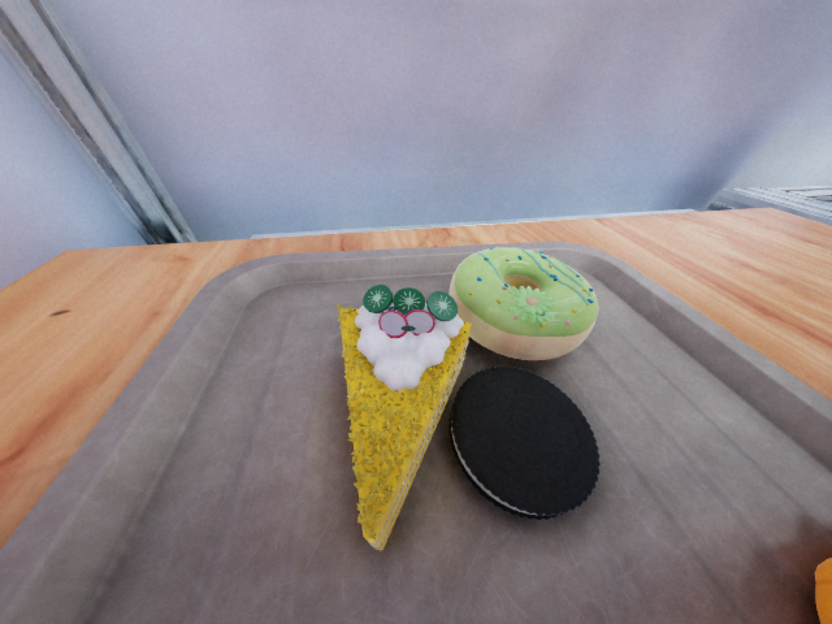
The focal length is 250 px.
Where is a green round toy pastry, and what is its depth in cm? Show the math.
Position in the image: (511, 302)
Opposite edges: (456, 270), (587, 335)
Size in the image = √((587 − 456)² + (335 − 270)²) = 146 px
Actual size ≈ 6.2 cm
Distance from the camera = focal length × actual size ÷ size in the image = 250 × 6.2 ÷ 146 = 10.6 cm
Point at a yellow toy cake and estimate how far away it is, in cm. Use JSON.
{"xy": [388, 360], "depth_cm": 7.3}
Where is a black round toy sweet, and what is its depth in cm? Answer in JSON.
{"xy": [551, 463], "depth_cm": 7.4}
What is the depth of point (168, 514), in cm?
7.1
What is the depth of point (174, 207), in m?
0.25
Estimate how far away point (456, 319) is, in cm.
8.7
